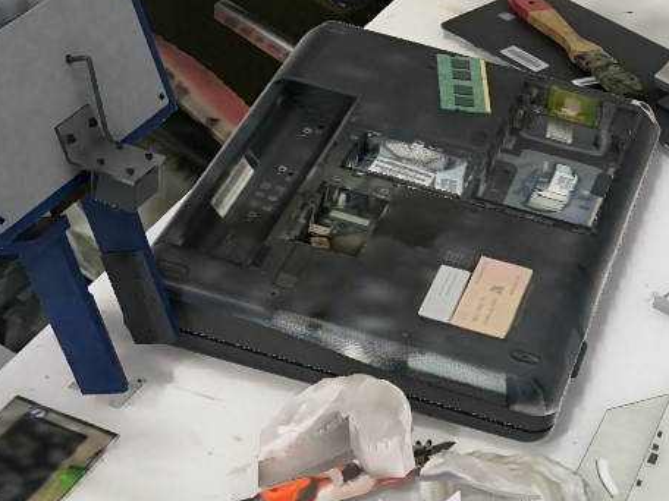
Calculate the distance from the point at [316, 409] to the flat rectangular panel seen at [13, 450].
Answer:
Around 14.3 centimetres.
The orange screwdriver seen at [319, 490] to the point at [512, 380], how far?
Answer:
Around 11.9 centimetres.
For the log: distance between the point at [471, 330] and the point at [443, 415]?
Answer:
Around 4.6 centimetres.
How far away does the flat rectangular panel seen at [13, 450] sit from the point where this was shot?
Answer:
Around 97.5 centimetres.
Estimate the real-world distance between the point at [263, 270] and the point at [534, 306].
Answer:
Around 13.9 centimetres.
